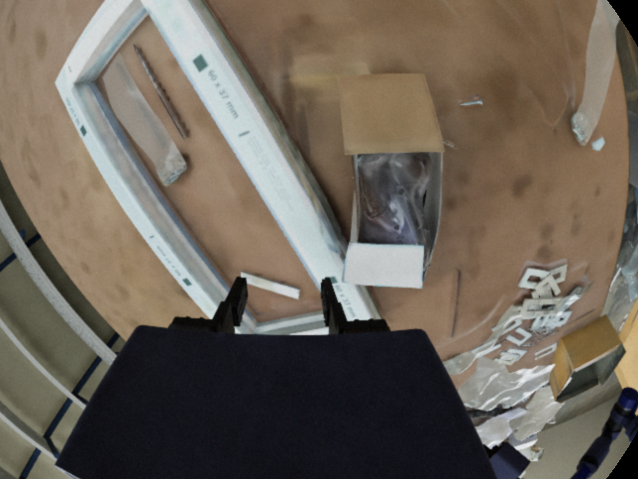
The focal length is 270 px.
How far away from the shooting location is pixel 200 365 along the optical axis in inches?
3.64

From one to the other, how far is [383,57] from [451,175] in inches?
5.33

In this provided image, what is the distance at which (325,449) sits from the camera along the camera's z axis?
0.07 m

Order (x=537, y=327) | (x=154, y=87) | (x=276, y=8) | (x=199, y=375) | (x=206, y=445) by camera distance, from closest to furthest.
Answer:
(x=206, y=445)
(x=199, y=375)
(x=276, y=8)
(x=154, y=87)
(x=537, y=327)

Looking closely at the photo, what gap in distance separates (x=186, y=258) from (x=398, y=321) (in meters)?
0.32

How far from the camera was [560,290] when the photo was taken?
0.30m

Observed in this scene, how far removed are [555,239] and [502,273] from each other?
0.09 meters

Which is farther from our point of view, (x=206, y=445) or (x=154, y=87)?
(x=154, y=87)

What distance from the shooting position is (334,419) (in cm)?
7.6

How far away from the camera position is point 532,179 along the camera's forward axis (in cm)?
23.6

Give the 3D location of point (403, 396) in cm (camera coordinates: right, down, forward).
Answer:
(3.2, 5.7, 8.4)

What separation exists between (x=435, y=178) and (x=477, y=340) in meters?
0.32

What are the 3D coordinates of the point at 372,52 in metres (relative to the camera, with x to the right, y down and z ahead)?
(0.053, -0.171, 0.205)

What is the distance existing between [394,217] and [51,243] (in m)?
0.82

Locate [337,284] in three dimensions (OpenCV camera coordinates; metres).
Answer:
(0.021, 0.051, 0.305)

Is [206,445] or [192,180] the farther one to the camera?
[192,180]

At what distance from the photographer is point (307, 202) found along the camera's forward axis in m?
0.25

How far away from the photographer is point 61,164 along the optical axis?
32.5 cm

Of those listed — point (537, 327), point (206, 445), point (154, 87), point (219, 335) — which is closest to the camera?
point (206, 445)

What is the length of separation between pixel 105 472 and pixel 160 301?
1.634 ft

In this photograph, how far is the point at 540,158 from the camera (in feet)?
0.73

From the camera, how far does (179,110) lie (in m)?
0.26

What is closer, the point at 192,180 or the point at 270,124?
the point at 270,124
